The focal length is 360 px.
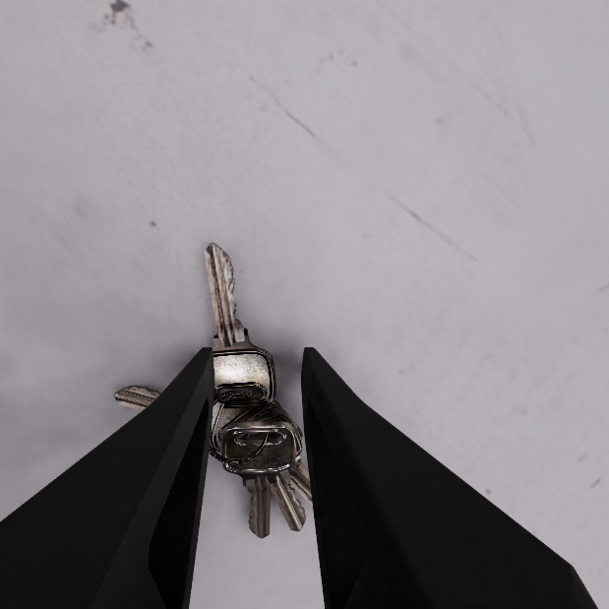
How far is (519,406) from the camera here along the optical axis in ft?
0.441

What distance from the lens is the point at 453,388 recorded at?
12.8cm

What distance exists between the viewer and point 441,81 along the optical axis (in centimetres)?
10.2

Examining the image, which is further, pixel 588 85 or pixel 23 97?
pixel 588 85

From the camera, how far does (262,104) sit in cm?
9.6

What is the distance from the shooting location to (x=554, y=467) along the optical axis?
5.68 inches

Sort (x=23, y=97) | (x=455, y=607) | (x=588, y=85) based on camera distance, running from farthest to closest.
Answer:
(x=588, y=85), (x=23, y=97), (x=455, y=607)

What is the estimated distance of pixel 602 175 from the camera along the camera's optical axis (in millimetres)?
117

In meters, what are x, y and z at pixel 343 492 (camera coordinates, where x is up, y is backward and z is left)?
(-0.047, -0.090, -0.009)

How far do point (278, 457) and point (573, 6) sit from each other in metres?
0.152

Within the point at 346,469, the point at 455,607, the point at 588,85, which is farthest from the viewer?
the point at 588,85

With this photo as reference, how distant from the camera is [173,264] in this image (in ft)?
0.337

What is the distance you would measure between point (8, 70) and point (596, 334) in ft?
0.626

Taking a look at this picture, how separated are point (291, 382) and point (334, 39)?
0.319 ft

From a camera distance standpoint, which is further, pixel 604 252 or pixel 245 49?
pixel 604 252

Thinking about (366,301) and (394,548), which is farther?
(366,301)

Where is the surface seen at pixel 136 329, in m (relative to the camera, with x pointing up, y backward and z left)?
(-0.008, -0.106, 0.052)

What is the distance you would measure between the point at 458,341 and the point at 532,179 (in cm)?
5.3

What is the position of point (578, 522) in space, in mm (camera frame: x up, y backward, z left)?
(-89, -154, -110)

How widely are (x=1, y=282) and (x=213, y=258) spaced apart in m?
0.061

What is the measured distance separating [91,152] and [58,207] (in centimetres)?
1.7

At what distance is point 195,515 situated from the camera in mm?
84

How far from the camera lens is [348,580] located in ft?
0.264
